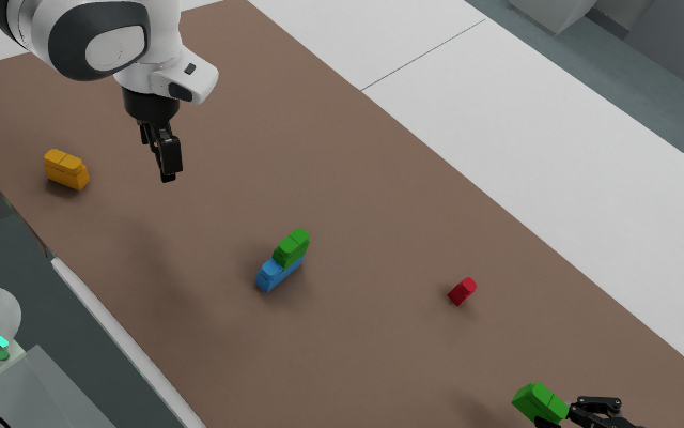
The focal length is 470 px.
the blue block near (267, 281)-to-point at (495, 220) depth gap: 29 centimeters
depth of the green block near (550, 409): 69 centimeters
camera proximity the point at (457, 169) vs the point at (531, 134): the point at (457, 169)
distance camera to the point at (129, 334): 72 centimeters
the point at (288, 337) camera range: 79 centimeters
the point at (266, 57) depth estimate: 122 centimeters
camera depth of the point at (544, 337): 93 centimeters
